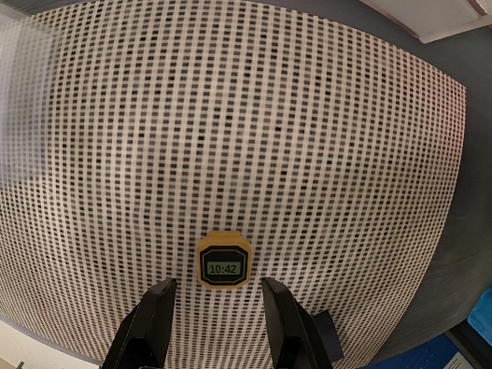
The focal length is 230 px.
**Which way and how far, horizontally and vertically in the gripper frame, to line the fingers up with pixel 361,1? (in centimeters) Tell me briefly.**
It's 9 centimeters right and 17 centimeters up.

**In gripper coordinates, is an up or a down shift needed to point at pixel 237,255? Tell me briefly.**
It's up in the gripper's frame.

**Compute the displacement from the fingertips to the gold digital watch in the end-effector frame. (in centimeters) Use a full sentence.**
Reaching the gold digital watch means the fingers travel 1 centimeter right, 1 centimeter up and 1 centimeter forward.

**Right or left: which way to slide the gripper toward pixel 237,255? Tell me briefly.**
In this image, pixel 237,255 sits on the gripper's right.

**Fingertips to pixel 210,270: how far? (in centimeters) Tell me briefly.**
Right now, pixel 210,270 is 1 centimeter from the gripper tips.

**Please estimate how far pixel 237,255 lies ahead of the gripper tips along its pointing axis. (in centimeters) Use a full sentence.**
The forward distance from the fingertips along the gripper's pointing direction to pixel 237,255 is 1 centimeter.

